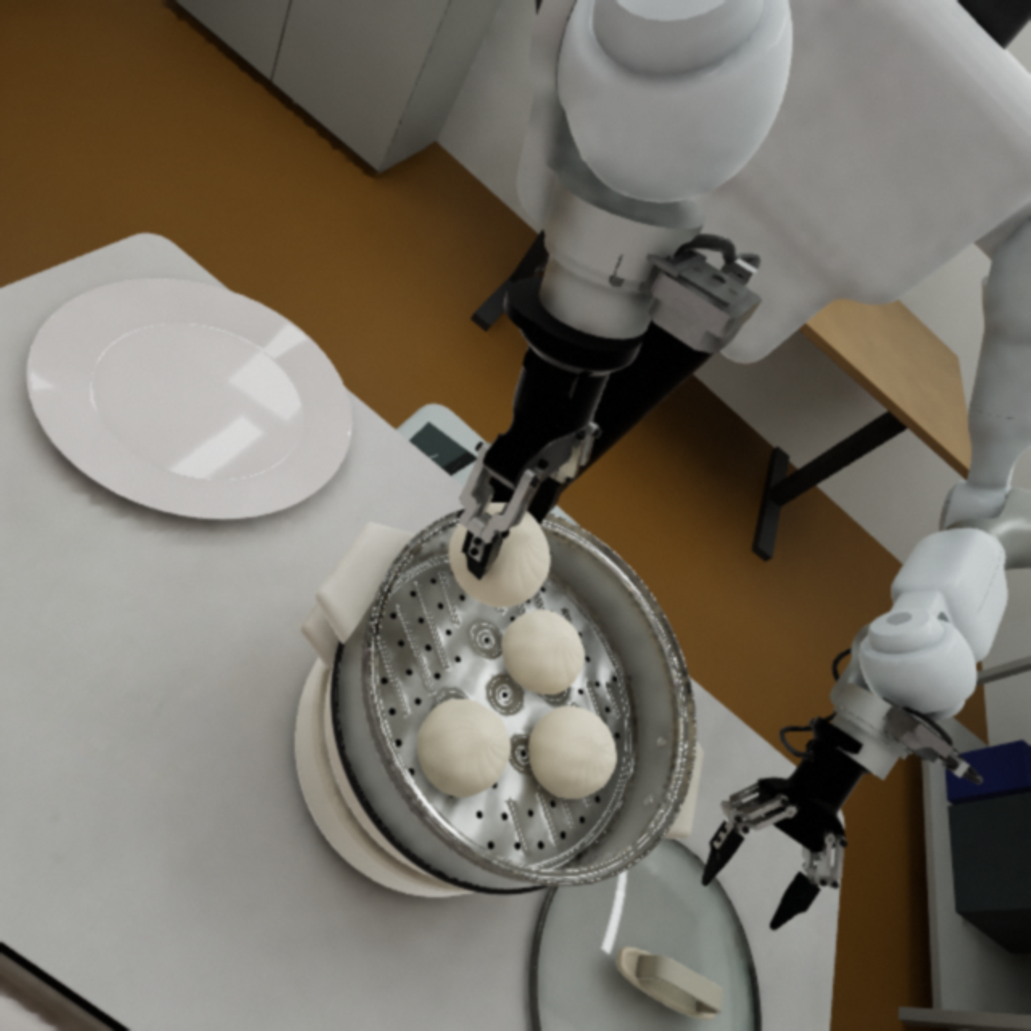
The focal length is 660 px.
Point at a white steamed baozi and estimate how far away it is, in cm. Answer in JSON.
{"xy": [474, 751], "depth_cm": 48.0}
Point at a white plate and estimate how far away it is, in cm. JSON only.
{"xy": [215, 377], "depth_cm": 74.6}
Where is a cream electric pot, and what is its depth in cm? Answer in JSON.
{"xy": [326, 748], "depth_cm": 53.6}
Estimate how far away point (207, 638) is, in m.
0.61
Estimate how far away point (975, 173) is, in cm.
62.7
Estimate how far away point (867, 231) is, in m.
0.69
